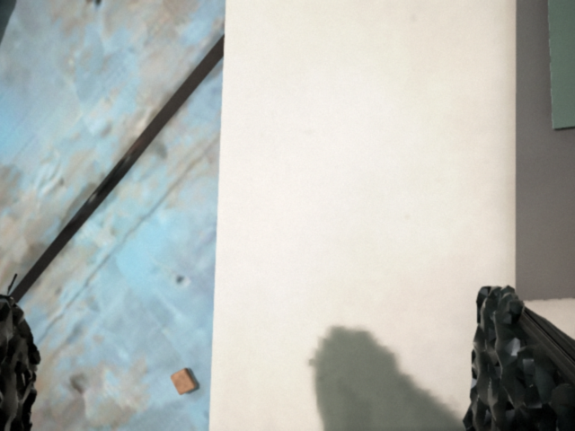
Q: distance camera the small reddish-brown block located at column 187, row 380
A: Close to 9.0 inches.
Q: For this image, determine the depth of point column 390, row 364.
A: About 5.8 inches from the camera.
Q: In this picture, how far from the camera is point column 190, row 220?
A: It's about 8.9 inches away.
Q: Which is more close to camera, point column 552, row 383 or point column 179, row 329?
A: I'd say point column 552, row 383.
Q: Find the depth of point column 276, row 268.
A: Roughly 6.0 inches from the viewpoint.
